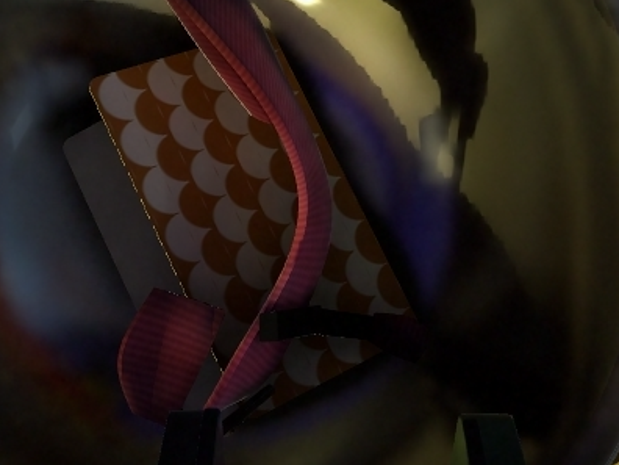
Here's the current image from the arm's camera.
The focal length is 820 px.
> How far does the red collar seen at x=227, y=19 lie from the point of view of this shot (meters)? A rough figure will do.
0.18
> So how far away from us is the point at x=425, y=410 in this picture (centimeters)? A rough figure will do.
20
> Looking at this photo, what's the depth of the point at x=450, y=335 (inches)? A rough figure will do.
8
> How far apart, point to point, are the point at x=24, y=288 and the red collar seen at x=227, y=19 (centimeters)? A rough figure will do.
10
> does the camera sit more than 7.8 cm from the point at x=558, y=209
yes
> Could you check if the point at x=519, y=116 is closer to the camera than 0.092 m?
no
